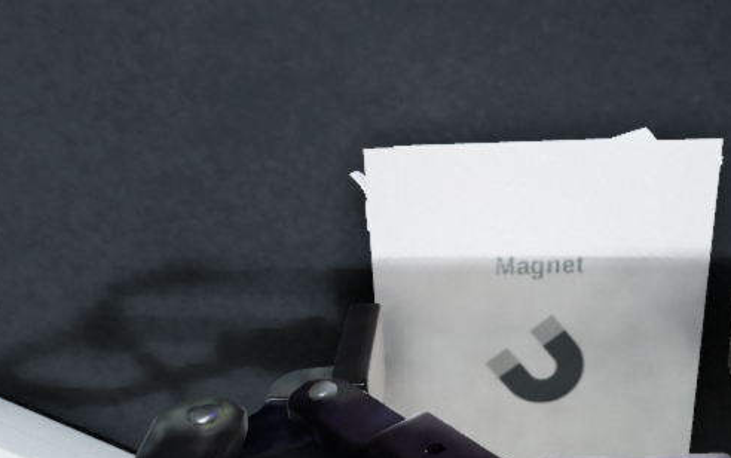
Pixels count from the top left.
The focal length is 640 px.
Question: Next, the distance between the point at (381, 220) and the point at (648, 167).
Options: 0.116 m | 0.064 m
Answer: 0.064 m

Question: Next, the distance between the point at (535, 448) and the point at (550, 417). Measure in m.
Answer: 0.010 m

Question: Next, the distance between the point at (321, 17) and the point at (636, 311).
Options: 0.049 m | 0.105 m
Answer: 0.105 m

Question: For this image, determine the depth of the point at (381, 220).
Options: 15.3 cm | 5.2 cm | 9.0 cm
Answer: 15.3 cm

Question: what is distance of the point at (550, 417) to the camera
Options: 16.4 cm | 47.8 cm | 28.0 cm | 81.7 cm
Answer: 16.4 cm

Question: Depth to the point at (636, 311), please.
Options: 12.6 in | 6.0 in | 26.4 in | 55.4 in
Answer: 6.0 in

